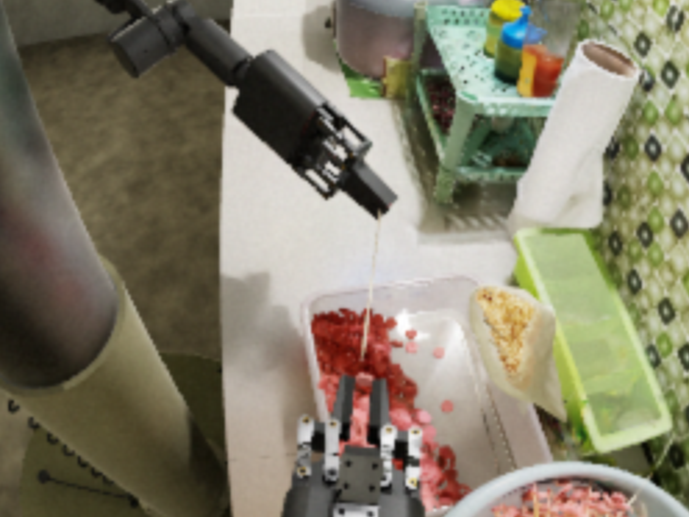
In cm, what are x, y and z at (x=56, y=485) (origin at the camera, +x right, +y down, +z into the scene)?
(-56.5, 43.4, 87.3)

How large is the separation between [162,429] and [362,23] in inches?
28.58

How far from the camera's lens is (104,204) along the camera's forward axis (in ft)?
5.818

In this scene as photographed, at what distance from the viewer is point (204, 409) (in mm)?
999

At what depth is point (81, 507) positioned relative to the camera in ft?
2.804

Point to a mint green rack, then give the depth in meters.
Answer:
[470, 101], 0.638 meters

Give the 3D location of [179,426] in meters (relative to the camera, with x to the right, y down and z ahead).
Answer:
(-0.204, 0.204, 0.611)

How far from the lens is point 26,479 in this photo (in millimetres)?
870

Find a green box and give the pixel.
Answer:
[587, 326]

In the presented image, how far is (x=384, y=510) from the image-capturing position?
31.2 centimetres

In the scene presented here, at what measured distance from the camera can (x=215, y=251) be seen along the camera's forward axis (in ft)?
5.505

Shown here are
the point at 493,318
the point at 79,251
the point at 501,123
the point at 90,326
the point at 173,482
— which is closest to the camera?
the point at 79,251

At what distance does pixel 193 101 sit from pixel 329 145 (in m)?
1.798

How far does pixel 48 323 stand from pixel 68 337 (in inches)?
1.11

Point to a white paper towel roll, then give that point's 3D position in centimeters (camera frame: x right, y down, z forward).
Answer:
[595,87], at (28.2, -19.5, 53.6)

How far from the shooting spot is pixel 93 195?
1.795 meters

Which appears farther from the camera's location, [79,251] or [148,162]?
[148,162]

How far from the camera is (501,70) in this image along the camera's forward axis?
73.1 centimetres

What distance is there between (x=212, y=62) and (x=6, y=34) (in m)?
0.355

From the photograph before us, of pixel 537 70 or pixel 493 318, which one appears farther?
pixel 537 70
